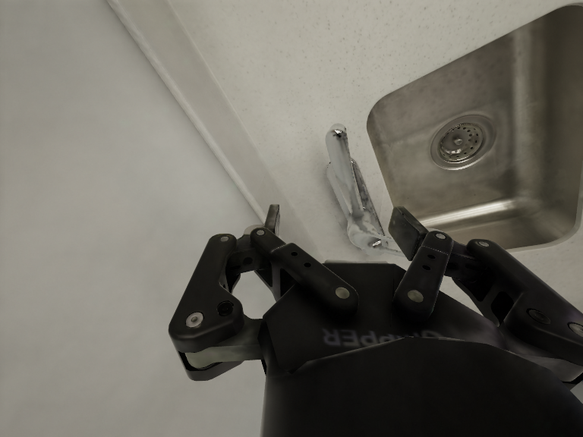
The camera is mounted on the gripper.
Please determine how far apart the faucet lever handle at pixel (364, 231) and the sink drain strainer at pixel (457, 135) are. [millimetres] 351mm
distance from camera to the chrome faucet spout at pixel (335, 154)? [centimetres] 25.7cm
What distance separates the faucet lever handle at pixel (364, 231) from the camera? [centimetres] 36.6cm
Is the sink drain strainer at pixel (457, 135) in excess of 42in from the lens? nope
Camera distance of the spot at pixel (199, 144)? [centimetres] 32.4cm
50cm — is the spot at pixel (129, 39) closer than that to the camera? yep
